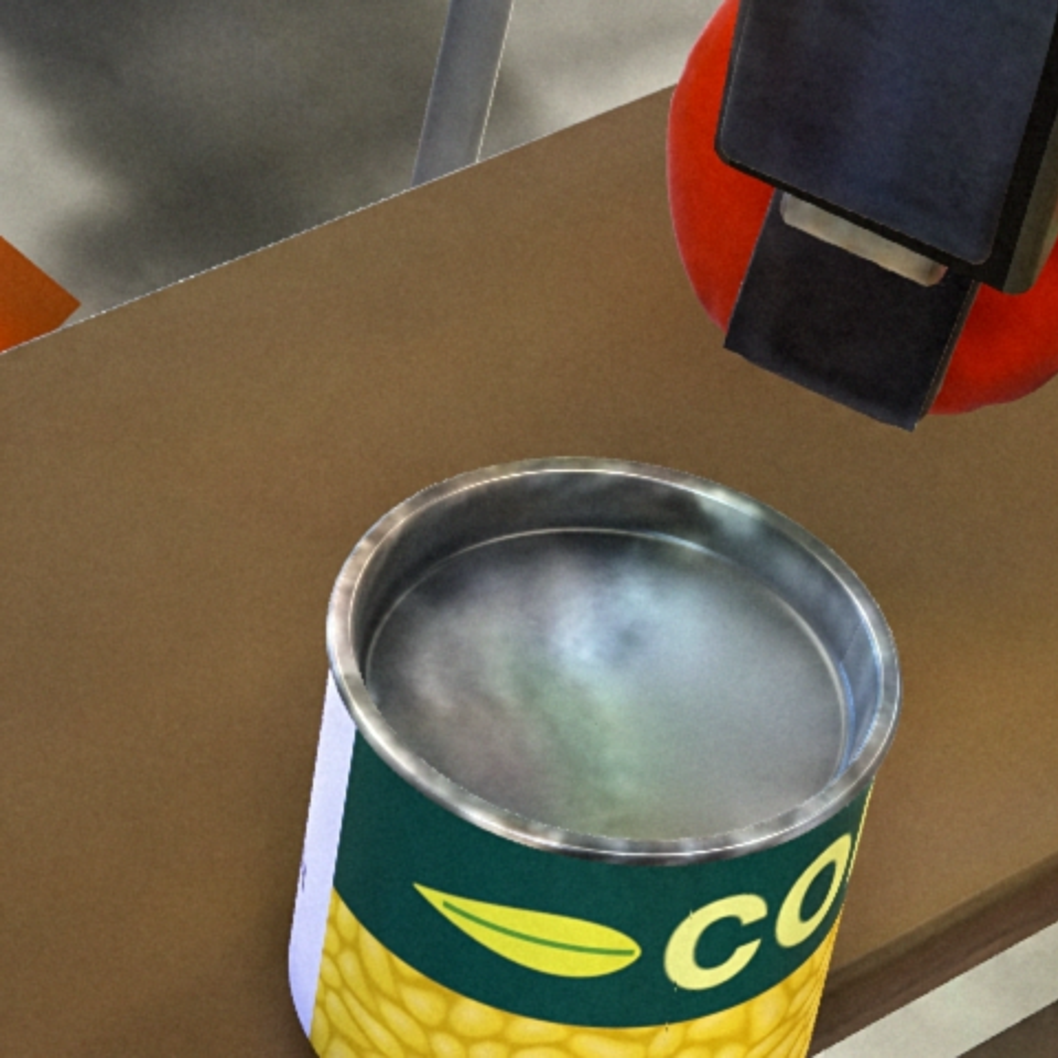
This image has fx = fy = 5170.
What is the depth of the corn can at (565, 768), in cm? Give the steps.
Real span ≈ 6.2 cm
Edges: (319, 741), (868, 803)
Span in pixels = √((868 − 319)² + (803 − 741)²) = 552 px
Distance = focal length × real span / span in pixels = 5170 × 6.2 / 552 = 58.1 cm
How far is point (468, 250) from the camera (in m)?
0.73
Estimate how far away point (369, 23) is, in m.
2.17
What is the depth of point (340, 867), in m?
0.59
